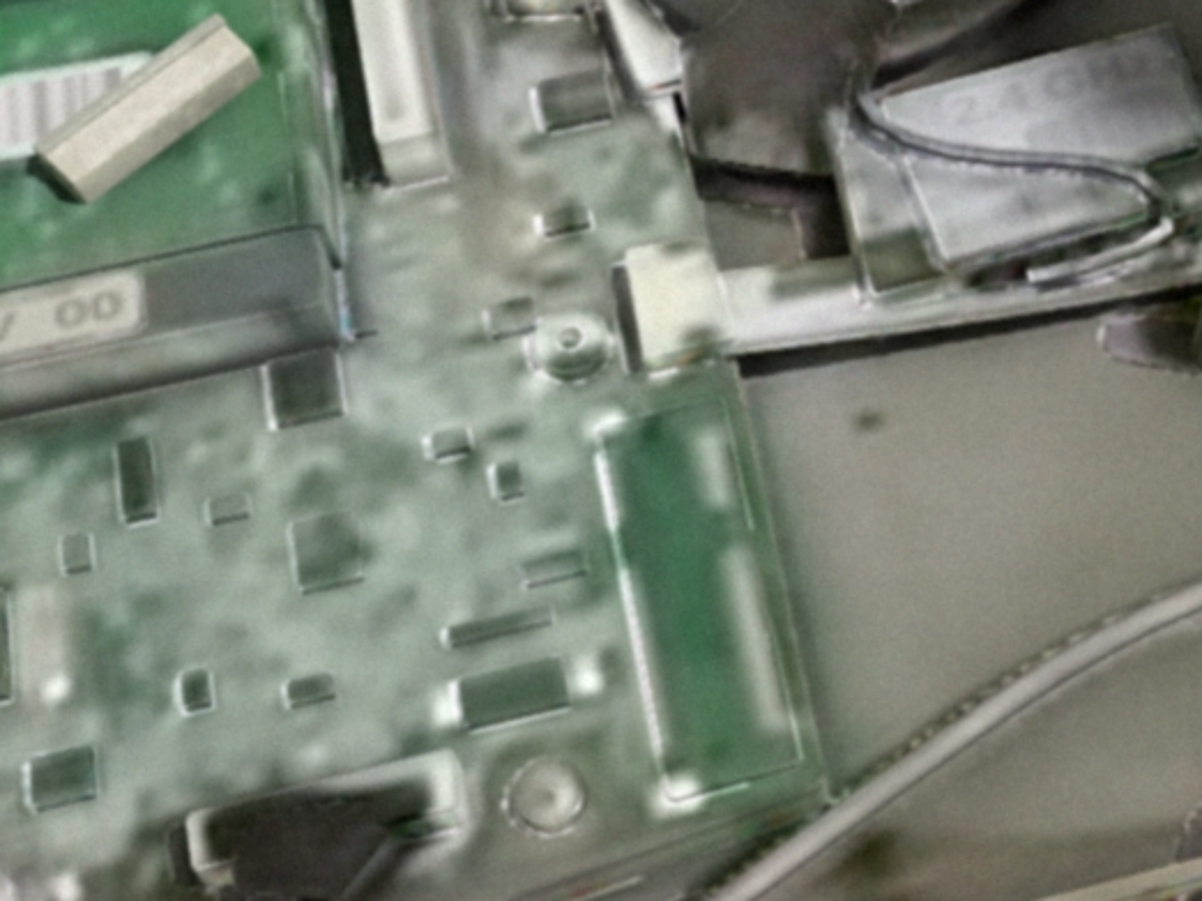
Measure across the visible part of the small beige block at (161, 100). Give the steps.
Physical size ≈ 1.8 cm
Edge pixels: (53, 179), (243, 42)
Apparent size = √((243 − 53)² + (179 − 42)²) = 234 px
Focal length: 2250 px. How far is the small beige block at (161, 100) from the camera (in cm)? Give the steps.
Depth = focal length × physical size / apparent size = 2250 × 1.8 / 234 = 17.3 cm
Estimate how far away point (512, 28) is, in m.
0.19
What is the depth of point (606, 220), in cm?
18.2
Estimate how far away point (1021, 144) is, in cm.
18.1
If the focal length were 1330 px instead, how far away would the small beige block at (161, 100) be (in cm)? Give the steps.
Depth = focal length × physical size / apparent size = 1330 × 1.8 / 234 = 10.2 cm
